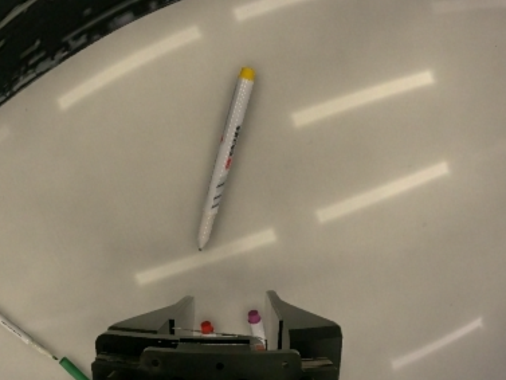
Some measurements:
hand lateral shift for the green pen cap at pixel (75, 375) (centimetres; positive means right): -16.7
the spot at pixel (86, 177) side relative to gripper (left/right): left
camera range to the green pen cap at pixel (75, 375) (centimetres): 26.4
the pen at pixel (207, 220) distance along gripper axis (centimetres): 2.6
